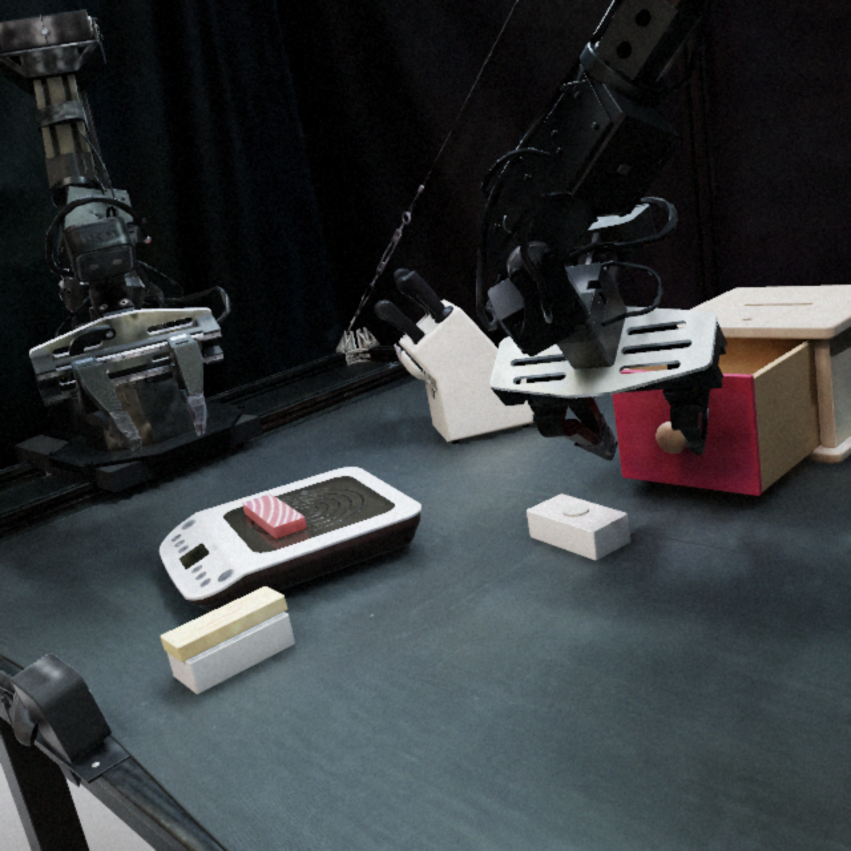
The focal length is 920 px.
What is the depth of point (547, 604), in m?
0.583
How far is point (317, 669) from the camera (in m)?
0.554
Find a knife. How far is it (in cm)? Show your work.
Pixel: (386, 313)
Opposite edges: (377, 302), (420, 341)
Size in pixels = sqrt((420 - 377)^2 + (341 - 302)^2) = 58 px
Actual size: about 5.6 cm
Depth = focal length * actual size / size in pixels = 920 * 5.6 / 58 = 88.8 cm
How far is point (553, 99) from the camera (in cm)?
45.5
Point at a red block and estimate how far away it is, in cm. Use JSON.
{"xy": [283, 517], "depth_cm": 68.4}
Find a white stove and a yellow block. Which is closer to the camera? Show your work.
White stove: pixel (213, 571), depth: about 65.0 cm
Yellow block: pixel (188, 644), depth: about 54.6 cm
Depths: 54.6 < 65.0
Answer: yellow block
